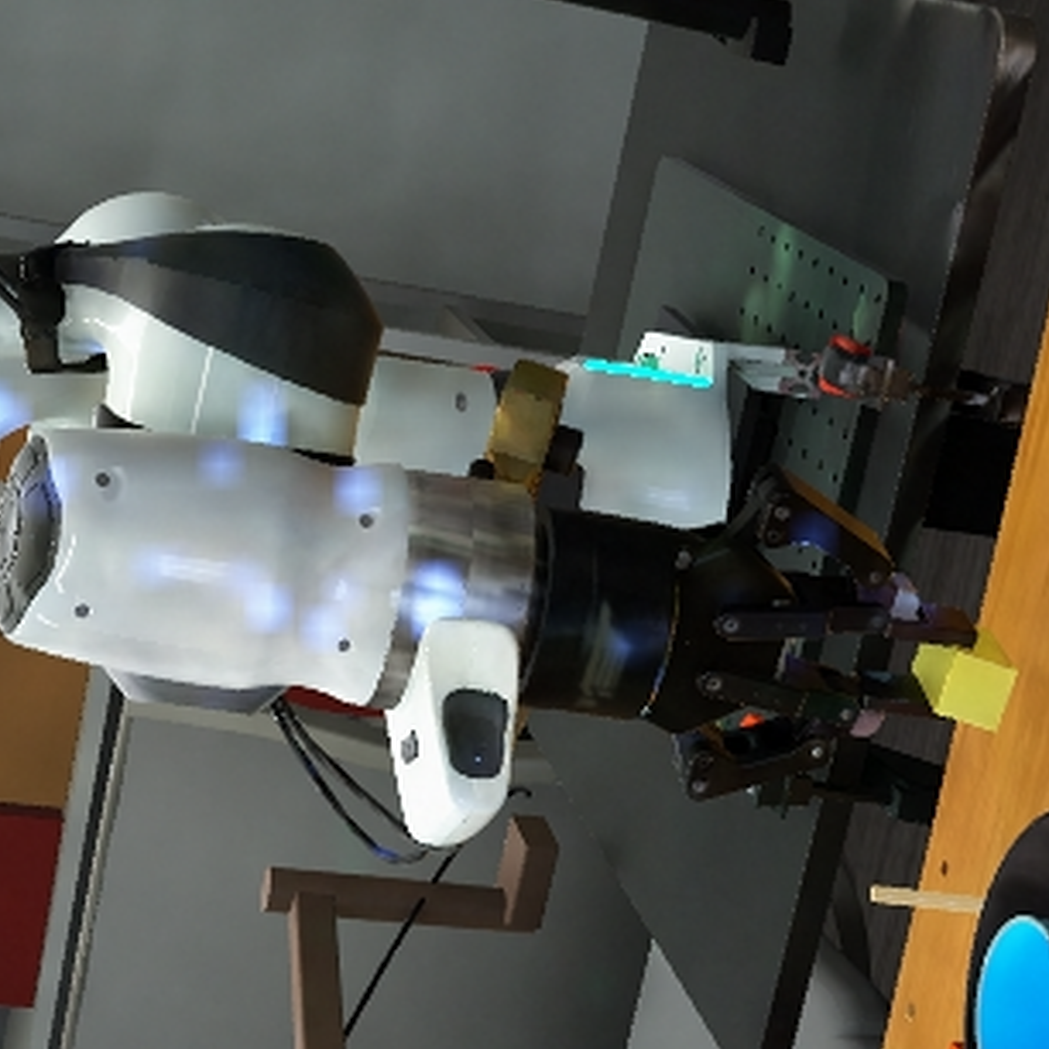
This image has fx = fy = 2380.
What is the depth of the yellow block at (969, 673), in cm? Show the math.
Actual span ≈ 4.1 cm
Opposite edges: (915, 656), (1011, 687)
Apparent span = √((1011 − 915)² + (687 − 656)²) = 101 px
Distance from the camera = focal length × actual span ÷ apparent span = 2380 × 4.1 ÷ 101 = 96.6 cm
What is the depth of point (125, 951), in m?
2.297
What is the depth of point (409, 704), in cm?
83.3
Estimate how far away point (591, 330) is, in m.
1.837
